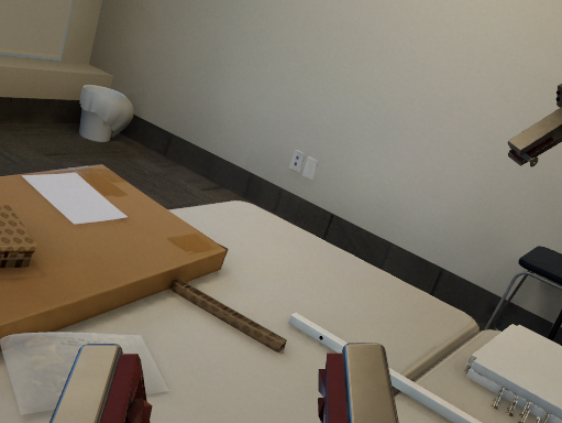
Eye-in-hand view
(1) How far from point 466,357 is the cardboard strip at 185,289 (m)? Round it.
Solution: ~0.47 m
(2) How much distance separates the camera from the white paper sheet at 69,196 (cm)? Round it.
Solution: ~113 cm
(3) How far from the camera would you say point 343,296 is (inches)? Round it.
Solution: ~49 in
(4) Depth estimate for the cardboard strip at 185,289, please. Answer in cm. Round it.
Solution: ~106 cm
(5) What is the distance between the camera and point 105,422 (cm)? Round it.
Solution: ~8 cm
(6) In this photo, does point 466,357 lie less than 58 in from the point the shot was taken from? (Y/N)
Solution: Y
